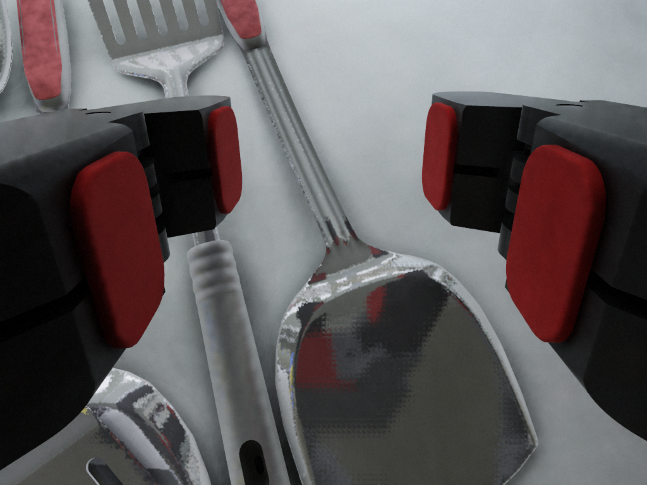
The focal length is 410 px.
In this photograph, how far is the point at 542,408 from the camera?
0.164 metres

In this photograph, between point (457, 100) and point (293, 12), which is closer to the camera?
point (457, 100)

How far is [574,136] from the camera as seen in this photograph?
72 mm

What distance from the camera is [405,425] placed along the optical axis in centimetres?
15.2

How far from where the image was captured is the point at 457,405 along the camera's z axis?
15.5 centimetres

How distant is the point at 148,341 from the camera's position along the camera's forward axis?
0.178 metres

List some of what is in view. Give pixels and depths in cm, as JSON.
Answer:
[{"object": "slotted turner", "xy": [219, 292], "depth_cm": 17.0}, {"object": "silver solid spatula", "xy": [446, 411], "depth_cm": 15.4}]

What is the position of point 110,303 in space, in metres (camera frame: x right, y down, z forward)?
(-0.036, 0.010, 0.069)

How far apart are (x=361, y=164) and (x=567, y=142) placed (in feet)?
0.473

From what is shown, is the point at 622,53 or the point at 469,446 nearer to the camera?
the point at 469,446

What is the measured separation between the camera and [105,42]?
0.244 meters

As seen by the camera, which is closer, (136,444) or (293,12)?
(136,444)

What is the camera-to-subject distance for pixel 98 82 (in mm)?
240

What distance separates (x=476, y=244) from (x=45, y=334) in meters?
0.175

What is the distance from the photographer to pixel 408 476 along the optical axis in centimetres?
14.9

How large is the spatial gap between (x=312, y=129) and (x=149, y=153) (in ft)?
0.389

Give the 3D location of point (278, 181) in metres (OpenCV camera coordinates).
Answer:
(-0.023, -0.031, 0.210)

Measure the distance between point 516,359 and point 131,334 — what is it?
0.503ft
